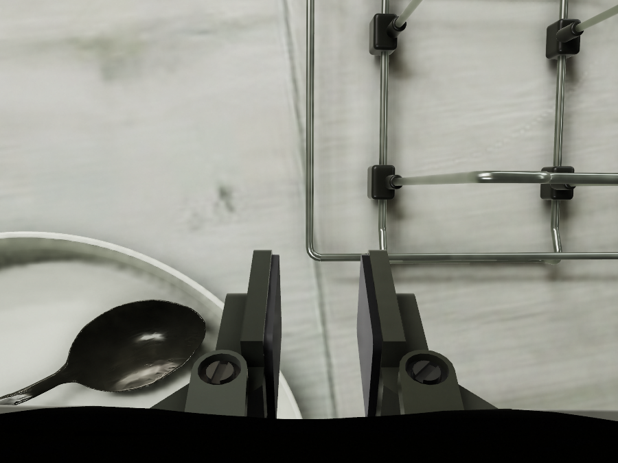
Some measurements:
> how far past the spot at pixel <242, 315> is the spot at pixel <496, 77>, depth-wise
(A) 3.6 cm
(B) 7.1 cm
(C) 26.6 cm
(D) 13.7 cm
D
> How far apart, point to point, are the wire dish rack at <566, 40> and the spot at pixel <524, 203>?
(A) 3.8 cm
(B) 7.8 cm
B
> distance from camera to the black spoon at <151, 349>?
(A) 27.6 cm
(B) 51.0 cm
A
> How far into the scene is the wire dish rack at <566, 40>, counting from the camera?
(A) 41.6 cm
(B) 64.9 cm
(C) 26.7 cm
C
> What's the depth to the spot at pixel <524, 203>?
(A) 19.0 cm
(B) 29.2 cm
(C) 45.0 cm
B
> Need depth of the spot at pixel <577, 162> from the camera.
(A) 60.4 cm
(B) 29.3 cm
B
> what depth is the spot at pixel <218, 244> at
(A) 6.7 cm
(B) 13.7 cm
(C) 28.1 cm
(D) 57.4 cm
C
